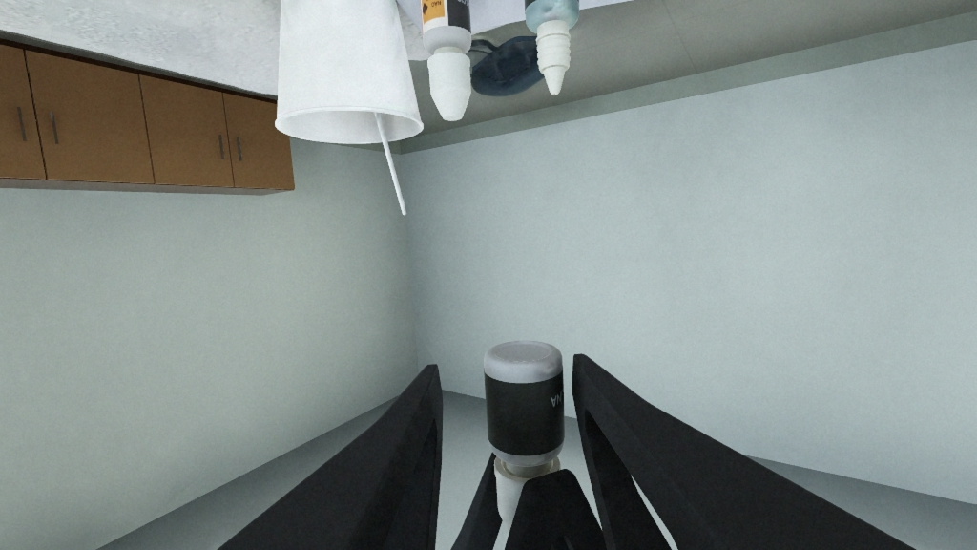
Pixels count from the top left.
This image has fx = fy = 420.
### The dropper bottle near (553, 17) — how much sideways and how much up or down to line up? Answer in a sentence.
Depth aside, aligning with the dropper bottle near (553, 17) needs a move of 0.9 in to the right and 3.6 in up.

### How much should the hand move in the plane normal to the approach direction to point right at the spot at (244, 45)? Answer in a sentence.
Move the gripper 5.6 in to the left and 3.3 in up.

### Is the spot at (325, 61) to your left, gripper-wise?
yes

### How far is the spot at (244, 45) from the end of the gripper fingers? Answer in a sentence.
The straight-line distance between the gripper tips and the spot at (244, 45) is 9.9 in.

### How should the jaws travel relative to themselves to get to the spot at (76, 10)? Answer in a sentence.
Your fingertips get to the spot at (76, 10) if you move the hand 7.7 in to the left, 3.8 in up and 5.8 in forward.

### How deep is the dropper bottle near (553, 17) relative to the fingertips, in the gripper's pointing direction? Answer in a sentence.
Along where the gripper points, the separation between its tips and the dropper bottle near (553, 17) is 4.0 in.

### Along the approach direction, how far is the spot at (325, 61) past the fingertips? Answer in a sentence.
In the gripper's forward direction, the gap from the tips to the spot at (325, 61) measures 4.2 in.

